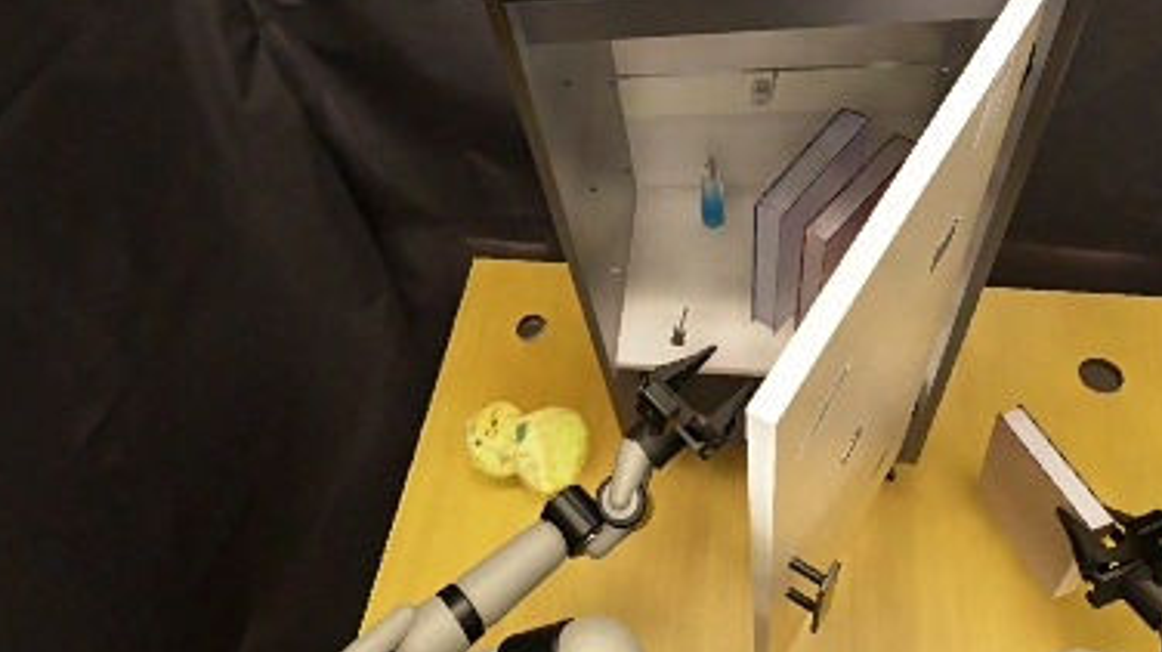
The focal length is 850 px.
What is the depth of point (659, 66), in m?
1.063
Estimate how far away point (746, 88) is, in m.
1.058
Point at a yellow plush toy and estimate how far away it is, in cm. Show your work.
Pixel: (514, 440)
Opposite edges: (467, 421), (583, 460)
Span in the image = √((583 − 467)² + (460 − 421)²) = 122 px
Real span ≈ 19.8 cm
Distance = focal length × real span ÷ span in the image = 850 × 19.8 ÷ 122 = 138.0 cm
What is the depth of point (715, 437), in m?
0.937
